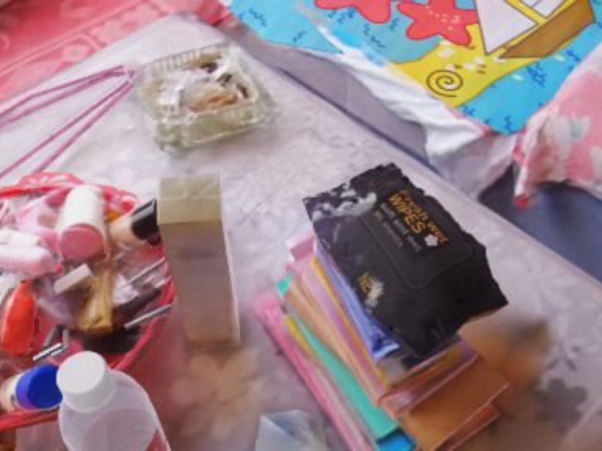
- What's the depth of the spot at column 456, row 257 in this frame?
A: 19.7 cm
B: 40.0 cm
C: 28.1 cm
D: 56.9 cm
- D
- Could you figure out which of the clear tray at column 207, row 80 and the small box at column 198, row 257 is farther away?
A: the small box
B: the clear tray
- B
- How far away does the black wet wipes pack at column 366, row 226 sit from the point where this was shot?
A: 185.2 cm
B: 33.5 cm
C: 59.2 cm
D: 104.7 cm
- C
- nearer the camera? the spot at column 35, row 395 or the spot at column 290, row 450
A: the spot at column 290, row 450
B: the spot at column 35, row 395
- B
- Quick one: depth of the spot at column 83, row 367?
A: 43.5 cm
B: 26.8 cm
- A
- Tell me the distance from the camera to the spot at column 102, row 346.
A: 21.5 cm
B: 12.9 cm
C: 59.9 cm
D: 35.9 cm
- C
